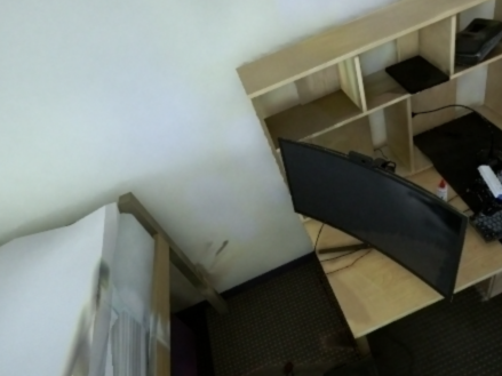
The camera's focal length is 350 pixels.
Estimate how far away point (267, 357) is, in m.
2.072
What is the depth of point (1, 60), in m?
1.197
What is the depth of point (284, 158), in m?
1.429
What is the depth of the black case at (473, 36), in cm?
143.1
